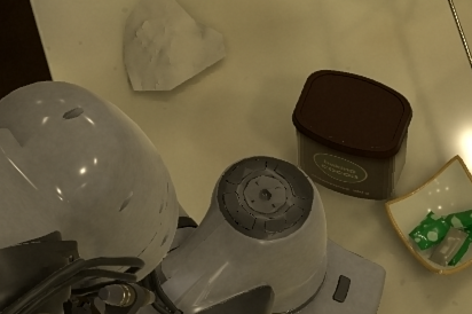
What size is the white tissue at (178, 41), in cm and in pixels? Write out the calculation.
Real size ≈ 9.1 cm
Edge pixels: (125, 41), (223, 41)
Size in the image = 223 - 125 = 98 px
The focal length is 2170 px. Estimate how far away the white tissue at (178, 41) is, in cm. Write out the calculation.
Depth = focal length × real size / size in the image = 2170 × 9.1 / 98 = 201.5 cm
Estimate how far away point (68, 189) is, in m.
1.253
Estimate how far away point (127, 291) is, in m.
1.210
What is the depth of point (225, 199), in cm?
154.6
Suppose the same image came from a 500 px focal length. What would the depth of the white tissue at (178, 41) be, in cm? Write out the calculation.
Depth = focal length × real size / size in the image = 500 × 9.1 / 98 = 46.4 cm
